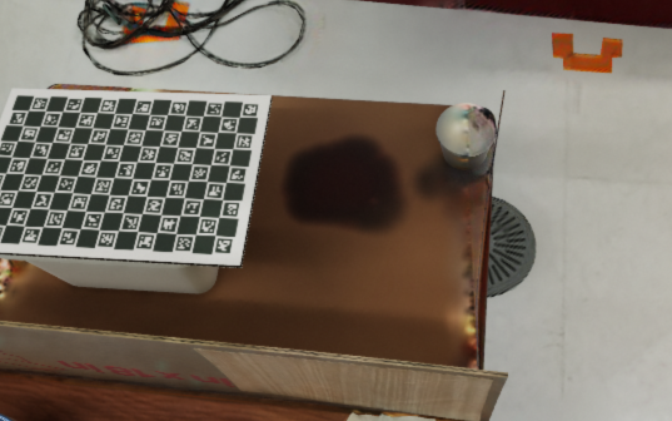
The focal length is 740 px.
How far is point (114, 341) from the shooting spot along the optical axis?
56.1cm

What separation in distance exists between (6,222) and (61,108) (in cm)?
14.2

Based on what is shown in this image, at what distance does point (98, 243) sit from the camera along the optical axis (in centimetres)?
74.6

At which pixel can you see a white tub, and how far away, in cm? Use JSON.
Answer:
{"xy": [184, 283], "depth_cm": 82.4}

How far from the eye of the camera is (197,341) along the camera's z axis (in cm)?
53.1

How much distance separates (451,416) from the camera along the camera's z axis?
643 mm

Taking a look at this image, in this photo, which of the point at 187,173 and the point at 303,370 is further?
the point at 187,173

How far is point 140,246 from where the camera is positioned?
739mm

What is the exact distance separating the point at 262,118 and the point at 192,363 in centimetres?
29.2

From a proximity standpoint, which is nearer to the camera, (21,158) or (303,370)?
(303,370)

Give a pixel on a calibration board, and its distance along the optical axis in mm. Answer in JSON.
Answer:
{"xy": [188, 167], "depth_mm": 775}

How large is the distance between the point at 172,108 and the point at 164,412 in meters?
0.324

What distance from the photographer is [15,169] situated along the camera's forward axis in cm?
79.9

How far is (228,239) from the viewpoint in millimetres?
731

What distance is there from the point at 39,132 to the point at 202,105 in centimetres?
18.0

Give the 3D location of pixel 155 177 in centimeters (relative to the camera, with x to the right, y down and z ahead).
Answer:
(-18.6, -3.4, 77.4)

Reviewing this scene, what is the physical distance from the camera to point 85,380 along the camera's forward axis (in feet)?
2.322

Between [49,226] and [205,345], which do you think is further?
[49,226]

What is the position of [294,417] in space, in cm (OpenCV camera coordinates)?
(-3.7, 18.5, 66.6)

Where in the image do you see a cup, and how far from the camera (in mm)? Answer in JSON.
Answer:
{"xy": [468, 140], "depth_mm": 844}
